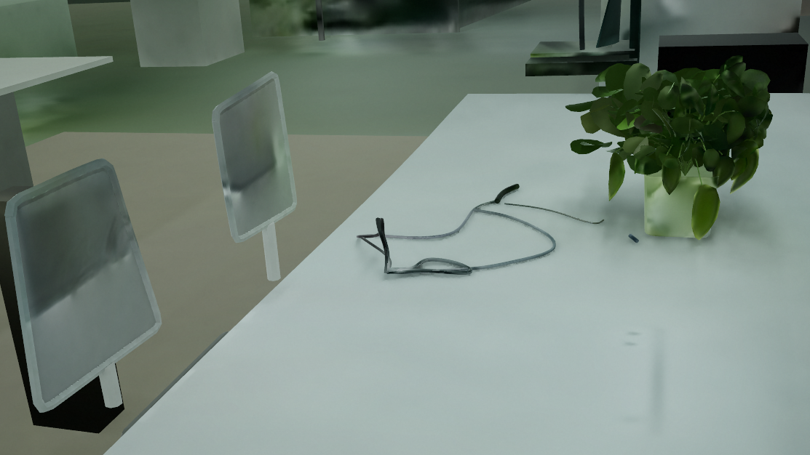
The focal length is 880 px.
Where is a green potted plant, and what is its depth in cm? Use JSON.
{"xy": [722, 115], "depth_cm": 151.1}
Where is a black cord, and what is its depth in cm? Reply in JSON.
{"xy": [383, 237], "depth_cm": 149.5}
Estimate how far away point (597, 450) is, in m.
0.989
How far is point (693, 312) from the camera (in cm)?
130.1
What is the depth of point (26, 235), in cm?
166.1
